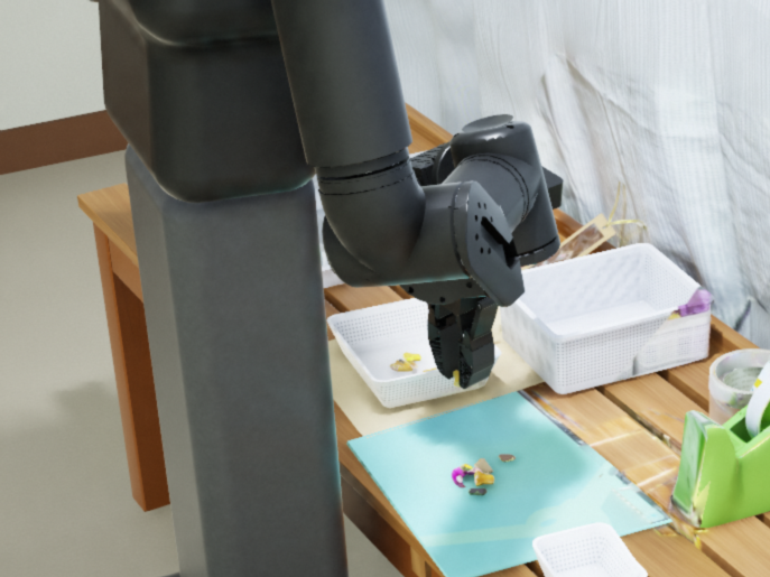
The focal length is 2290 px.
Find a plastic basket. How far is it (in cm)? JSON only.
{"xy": [585, 296], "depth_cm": 252.9}
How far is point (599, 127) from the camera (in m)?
2.569
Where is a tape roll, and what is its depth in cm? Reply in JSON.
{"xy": [742, 401], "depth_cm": 224.8}
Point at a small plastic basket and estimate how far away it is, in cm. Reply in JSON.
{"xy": [605, 576], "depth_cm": 209.8}
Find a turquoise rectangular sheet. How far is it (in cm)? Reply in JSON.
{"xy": [567, 492], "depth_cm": 223.3}
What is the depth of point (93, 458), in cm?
320.8
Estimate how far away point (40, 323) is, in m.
3.565
